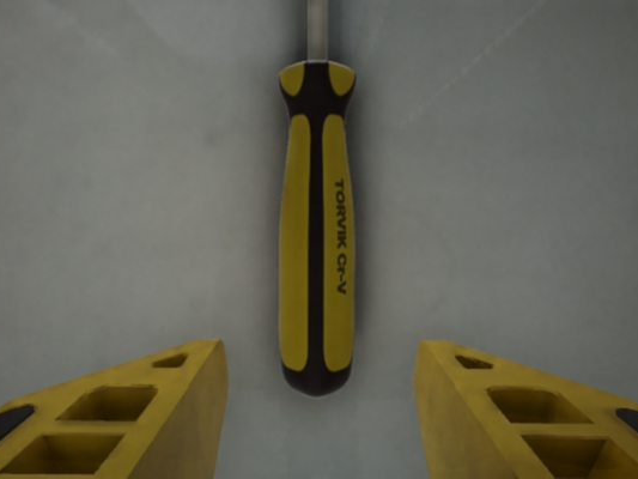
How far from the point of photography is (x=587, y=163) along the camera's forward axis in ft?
0.44

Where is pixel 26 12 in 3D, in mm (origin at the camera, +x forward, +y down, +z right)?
(131, -65, -84)

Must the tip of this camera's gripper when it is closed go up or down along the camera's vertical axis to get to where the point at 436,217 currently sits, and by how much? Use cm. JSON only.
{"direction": "up", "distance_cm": 3.2}

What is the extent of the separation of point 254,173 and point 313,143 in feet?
0.08

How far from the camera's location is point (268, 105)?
13.3cm

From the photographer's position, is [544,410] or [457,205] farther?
[457,205]

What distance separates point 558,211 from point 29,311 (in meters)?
0.16

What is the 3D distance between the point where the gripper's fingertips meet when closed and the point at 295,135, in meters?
0.06

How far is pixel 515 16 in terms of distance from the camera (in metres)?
0.13

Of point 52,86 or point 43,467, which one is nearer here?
point 43,467

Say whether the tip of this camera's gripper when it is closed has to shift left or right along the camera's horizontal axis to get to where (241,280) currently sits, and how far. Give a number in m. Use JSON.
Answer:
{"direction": "left", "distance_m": 0.023}

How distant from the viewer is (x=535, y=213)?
5.33 inches

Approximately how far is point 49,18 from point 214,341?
109mm

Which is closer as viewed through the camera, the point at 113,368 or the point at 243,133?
the point at 113,368

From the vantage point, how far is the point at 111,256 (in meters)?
0.14

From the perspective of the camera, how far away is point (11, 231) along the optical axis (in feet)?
0.44

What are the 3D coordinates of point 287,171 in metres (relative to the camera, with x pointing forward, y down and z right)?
(0.122, -0.018, -0.008)

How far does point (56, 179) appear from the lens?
134 millimetres

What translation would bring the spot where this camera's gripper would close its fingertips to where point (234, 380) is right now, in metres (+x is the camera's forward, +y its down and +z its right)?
(0.042, 0.017, -0.026)

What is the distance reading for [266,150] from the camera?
0.13m

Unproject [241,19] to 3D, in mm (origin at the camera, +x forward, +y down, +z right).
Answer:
(131, -63, -22)

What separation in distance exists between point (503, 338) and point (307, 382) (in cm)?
6.1

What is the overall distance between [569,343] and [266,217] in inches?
3.82

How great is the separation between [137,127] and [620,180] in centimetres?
14.1

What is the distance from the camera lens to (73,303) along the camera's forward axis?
0.447 ft
